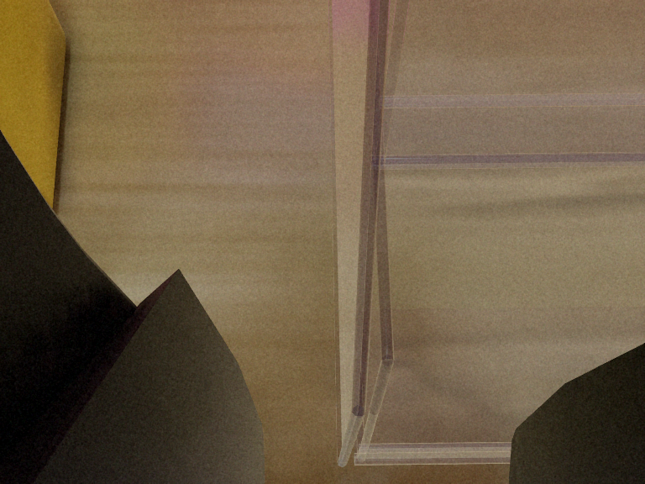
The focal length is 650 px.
Find the depth of the spot at [161, 101]. Measure in mm. Return JSON.
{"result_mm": 205}
How far apart, point to point, are the spot at [214, 290] and the spot at [299, 177], in mm? Return JSON.
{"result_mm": 42}
Depth estimate for the spot at [214, 290], please. Measure in mm. Return JSON.
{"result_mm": 177}
depth from camera for the spot at [64, 191]
Measure in mm. Return JSON.
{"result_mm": 191}
If I'm looking through this camera, how far away is the spot at [243, 318], in mm? Return JSON.
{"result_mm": 173}
Work out how far the spot at [243, 318] is from the spot at [323, 264]. Measure in mm. Return JSON.
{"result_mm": 27}
Give me the range from the camera to the spot at [207, 197]. Measure in mm. Return JSON.
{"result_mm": 190}
